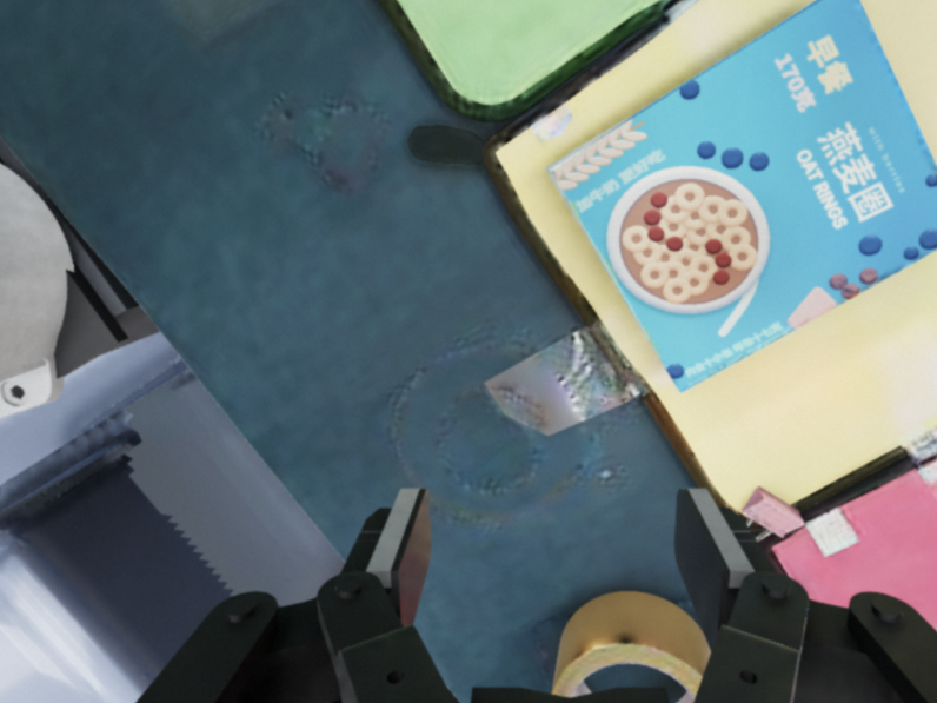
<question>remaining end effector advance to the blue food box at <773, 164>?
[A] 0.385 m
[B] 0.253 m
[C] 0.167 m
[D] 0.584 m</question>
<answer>C</answer>
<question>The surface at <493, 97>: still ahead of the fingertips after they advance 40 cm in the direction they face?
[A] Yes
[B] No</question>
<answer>B</answer>
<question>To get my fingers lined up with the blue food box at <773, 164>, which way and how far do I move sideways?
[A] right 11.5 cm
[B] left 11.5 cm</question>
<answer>A</answer>
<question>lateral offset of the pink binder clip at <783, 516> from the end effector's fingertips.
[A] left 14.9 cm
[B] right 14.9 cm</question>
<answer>B</answer>
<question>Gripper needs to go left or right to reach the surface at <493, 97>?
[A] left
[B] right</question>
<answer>A</answer>
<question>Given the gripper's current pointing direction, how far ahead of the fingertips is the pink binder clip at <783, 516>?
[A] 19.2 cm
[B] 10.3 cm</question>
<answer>A</answer>
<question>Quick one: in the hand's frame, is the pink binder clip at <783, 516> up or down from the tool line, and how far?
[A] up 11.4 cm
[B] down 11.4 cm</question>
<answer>B</answer>
